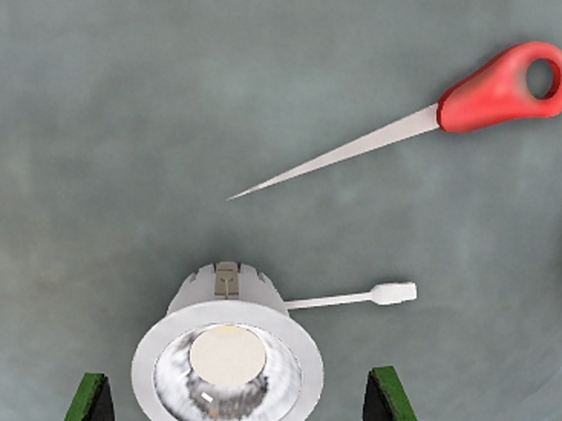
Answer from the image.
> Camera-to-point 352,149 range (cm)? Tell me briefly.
The depth of point 352,149 is 17.3 centimeters.
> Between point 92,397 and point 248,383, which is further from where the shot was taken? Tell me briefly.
Depth comparison of point 248,383 and point 92,397: the farther is point 248,383.
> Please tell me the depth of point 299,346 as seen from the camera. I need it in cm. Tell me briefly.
Point 299,346 has a depth from the camera of 13.7 centimeters.
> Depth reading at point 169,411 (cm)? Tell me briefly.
Relative to the camera, point 169,411 sits at a depth of 14.2 centimeters.
